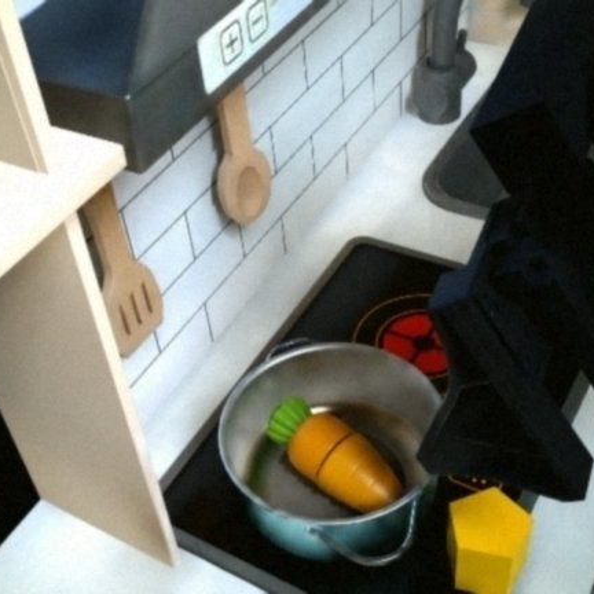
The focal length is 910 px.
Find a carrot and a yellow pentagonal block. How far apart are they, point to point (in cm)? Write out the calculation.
Carrot: pixel (349, 480), depth ≈ 48.5 cm
Yellow pentagonal block: pixel (494, 556), depth ≈ 43.5 cm
Difference in the image plane ≈ 6.8 cm
Depth difference = 48.5 - 43.5 = 5.0 cm
Total distance = sqrt(difference in the image plane^2 + depth difference^2) = sqrt(6.8^2 + 5.0^2) = 8.4 cm
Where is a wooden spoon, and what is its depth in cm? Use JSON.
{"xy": [249, 169], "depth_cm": 55.1}
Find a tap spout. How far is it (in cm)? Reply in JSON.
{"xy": [442, 40], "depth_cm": 72.9}
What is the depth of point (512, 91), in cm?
28.1
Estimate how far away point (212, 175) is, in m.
0.560
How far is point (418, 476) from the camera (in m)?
0.516
